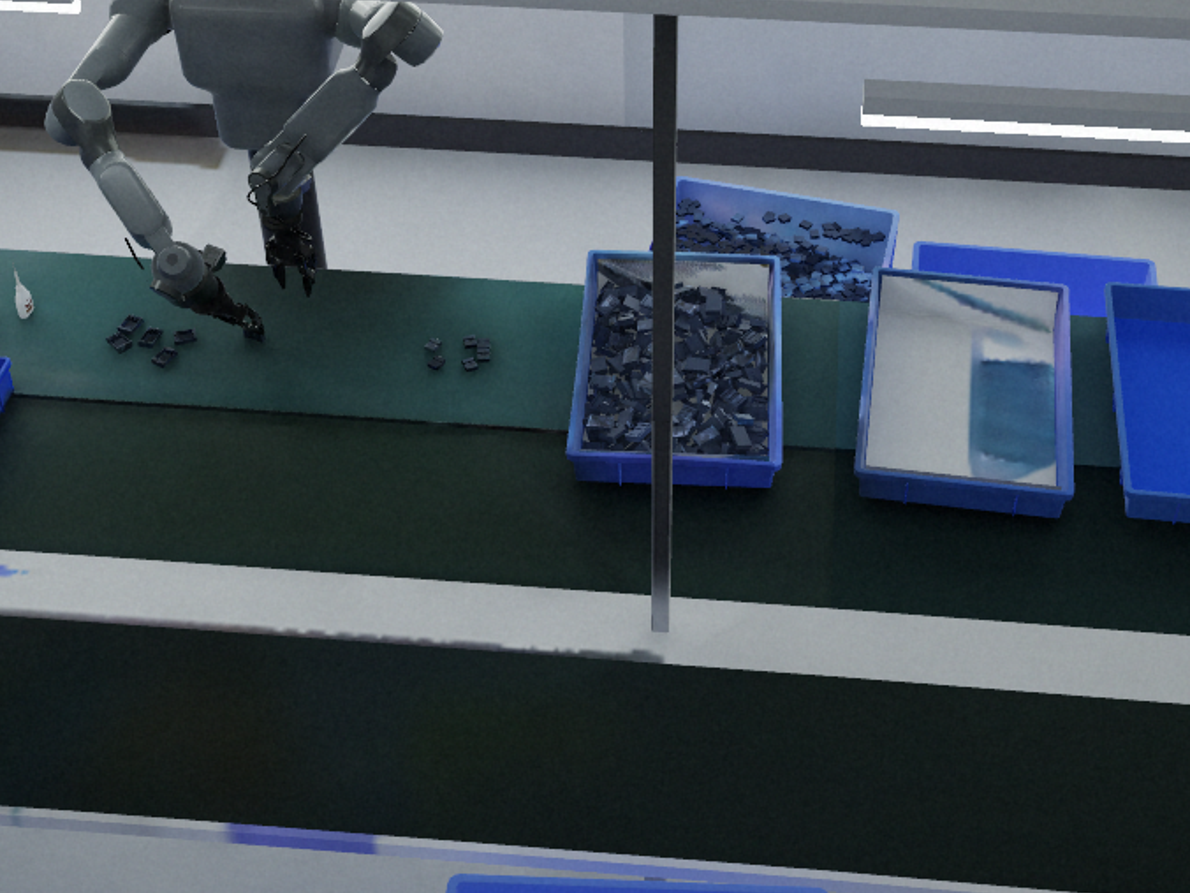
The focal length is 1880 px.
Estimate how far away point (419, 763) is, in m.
2.990
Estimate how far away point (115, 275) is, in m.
3.909
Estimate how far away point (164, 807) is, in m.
2.935
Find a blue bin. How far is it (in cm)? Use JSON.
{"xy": [933, 344], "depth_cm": 371.3}
